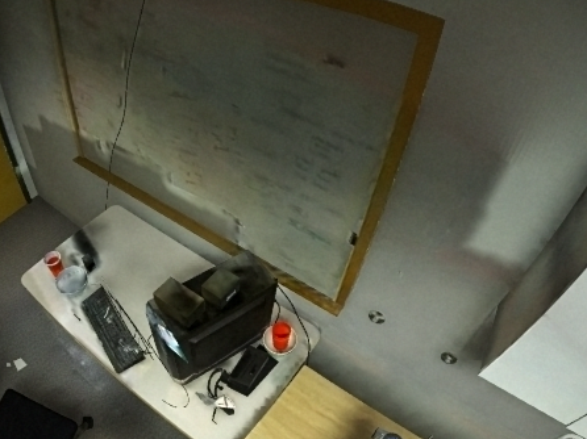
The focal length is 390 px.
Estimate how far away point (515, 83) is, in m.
0.74
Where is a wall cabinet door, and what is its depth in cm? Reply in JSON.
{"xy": [560, 367], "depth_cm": 76.4}
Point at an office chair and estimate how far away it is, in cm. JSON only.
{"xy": [9, 437], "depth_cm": 153.6}
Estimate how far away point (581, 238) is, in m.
0.68
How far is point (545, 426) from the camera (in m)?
1.29
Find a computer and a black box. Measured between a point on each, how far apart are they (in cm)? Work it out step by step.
Computer: at (236, 320), depth: about 142.7 cm
Black box: at (252, 366), depth: about 160.9 cm
Offset in the image plane: about 24.2 cm
Depth offset = 160.9 - 142.7 = 18.2 cm
Distance = sqrt(offset in the image plane^2 + depth offset^2) = sqrt(24.2^2 + 18.2^2) = 30.3 cm
